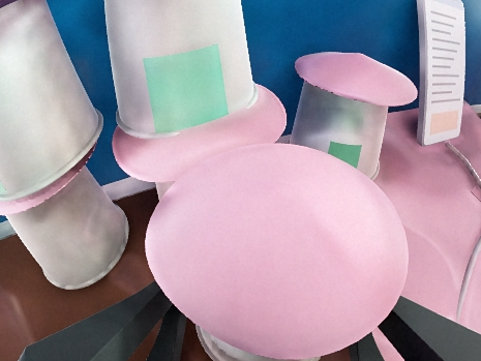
The white phone at (436, 52) lies ahead of the gripper tips, along the gripper axis, by 12.9 centimeters.
With the gripper as reference, the white phone at (436, 52) sits to the right.
To bring the jaws onto the white phone at (436, 52) vertically in the wrist view, the gripper should travel 11.2 centimeters up.
Relative to the jaws, the side-to-side position of the spot at pixel (148, 160) is 4.5 centimeters to the left.
In the wrist camera frame, the gripper points at the spot at pixel (148, 160) by going up.
To reach the spot at pixel (147, 203), the hand has to go left.
